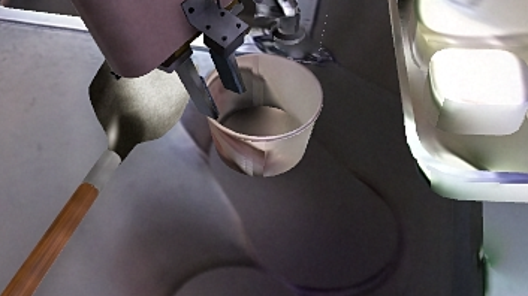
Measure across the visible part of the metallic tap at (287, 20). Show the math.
True size ≈ 4.8 cm
Edges: (287, 1), (287, 44)
Apparent size = 44 - 1 = 43 px
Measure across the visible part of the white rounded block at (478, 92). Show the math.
True size ≈ 6.6 cm
Edges: (478, 49), (478, 134)
Apparent size = 134 - 49 = 85 px
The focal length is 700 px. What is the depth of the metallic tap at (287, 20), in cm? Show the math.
Depth = focal length × true size / apparent size = 700 × 4.8 / 43 = 78.1 cm
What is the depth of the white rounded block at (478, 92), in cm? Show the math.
Depth = focal length × true size / apparent size = 700 × 6.6 / 85 = 54.4 cm
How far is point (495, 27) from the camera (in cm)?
54.9
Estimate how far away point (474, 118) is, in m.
0.506
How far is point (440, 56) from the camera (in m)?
0.528
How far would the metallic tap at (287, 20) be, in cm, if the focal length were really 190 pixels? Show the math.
Depth = focal length × true size / apparent size = 190 × 4.8 / 43 = 21.2 cm
